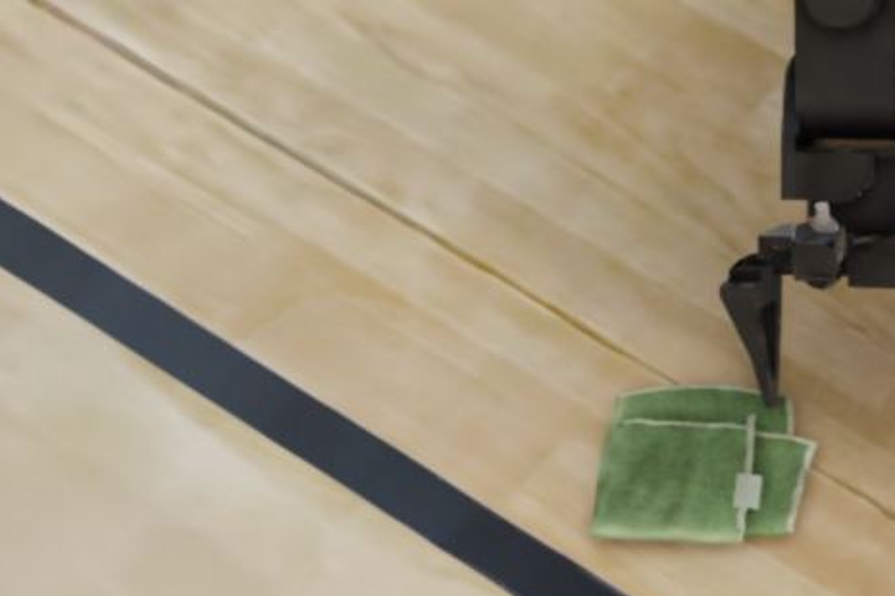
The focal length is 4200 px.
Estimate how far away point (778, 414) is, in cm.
240.2
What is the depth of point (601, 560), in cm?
234.9
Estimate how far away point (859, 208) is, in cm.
233.4
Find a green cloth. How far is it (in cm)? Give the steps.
Location: (663, 458)
Edges: (600, 459), (808, 467)
Size in pixels = √((808 − 600)² + (467 − 459)²) = 208 px
Physical size ≈ 11.8 cm
Depth = focal length × physical size ÷ size in pixels = 4200 × 11.8 ÷ 208 = 238.3 cm
